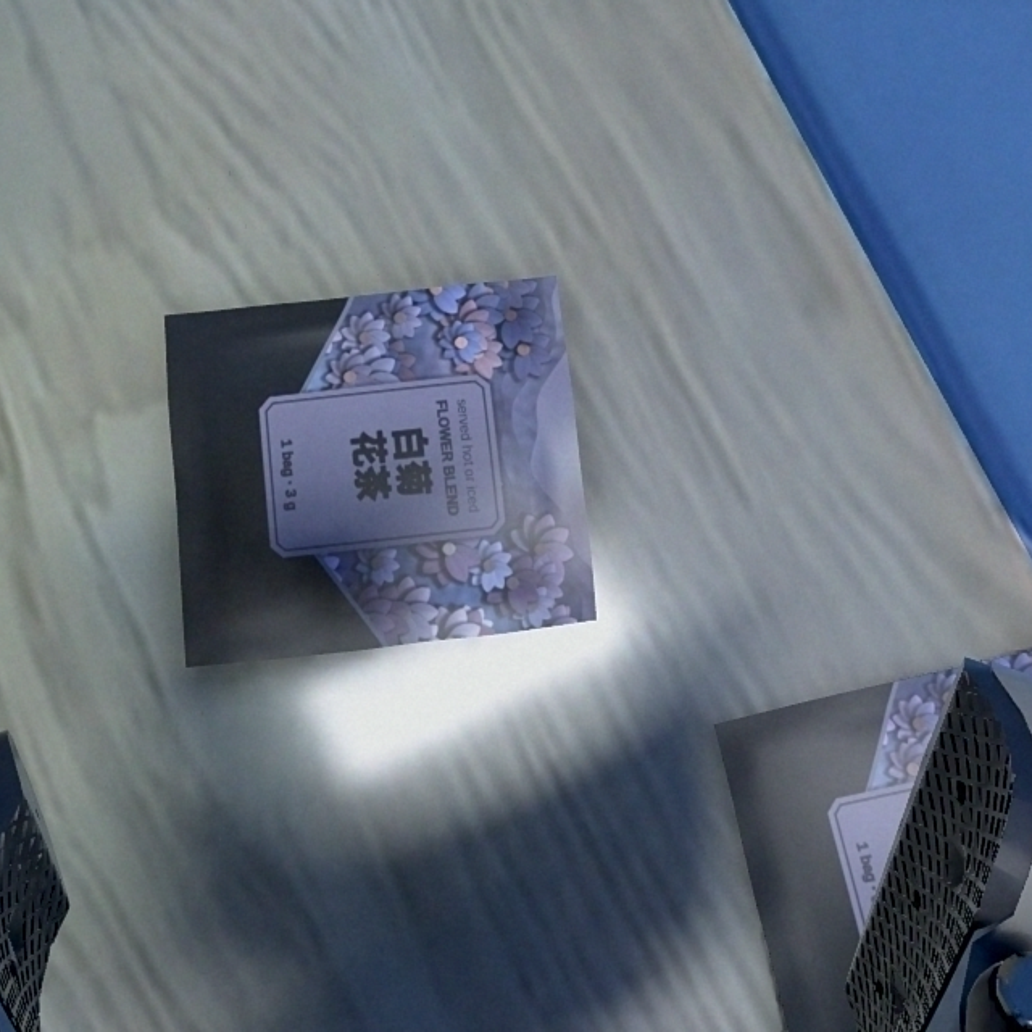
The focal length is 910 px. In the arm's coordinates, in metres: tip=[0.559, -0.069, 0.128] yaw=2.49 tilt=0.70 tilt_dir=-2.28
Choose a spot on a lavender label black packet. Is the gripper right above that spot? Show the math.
Lavender label black packet: pixel (450, 426)
Going straight down, the gripper lands at: (462, 661)
Offset right in the image ≈ -0.002 m
Offset up in the image ≈ 0.051 m
Image right, in the arm's axes = (cos(yaw), sin(yaw)) = (cos(2.49), sin(2.49)) = (-0.795, 0.606)
Image up, in the arm's axes = (-sin(yaw), cos(yaw)) = (-0.606, -0.795)
Move = offset right × image right + offset up × image up = -0.002 × (-0.795, 0.606) + 0.051 × (-0.606, -0.795) = (-0.029, -0.042) m
New position = tip + move = (0.559, -0.069) + (-0.029, -0.042) = (0.530, -0.111) m
Length of the move = √((-0.029)² + (-0.042)²) = 0.051 m
Lined up (within 0.02 m)? 0.051 ≥ 0.02, so no
